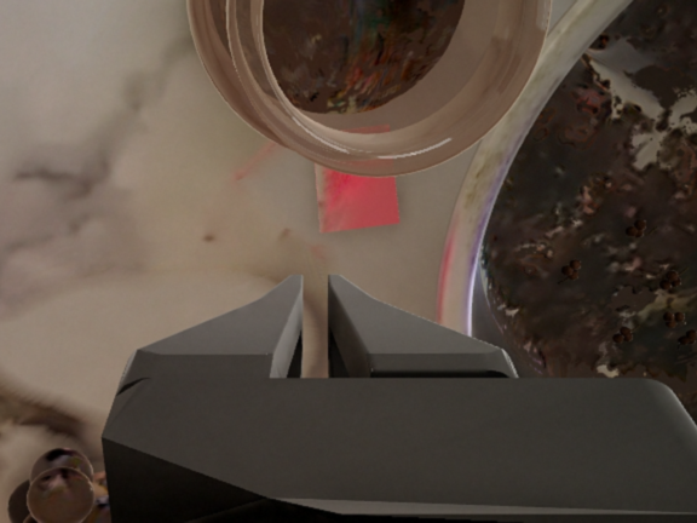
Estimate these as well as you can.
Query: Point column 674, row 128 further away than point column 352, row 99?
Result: Yes
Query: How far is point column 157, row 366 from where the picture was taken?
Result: 0.091 meters
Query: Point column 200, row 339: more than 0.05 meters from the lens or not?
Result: Yes
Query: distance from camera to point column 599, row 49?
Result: 0.282 meters
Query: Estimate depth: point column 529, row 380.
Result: 0.091 meters
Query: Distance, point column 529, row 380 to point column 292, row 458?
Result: 0.031 meters
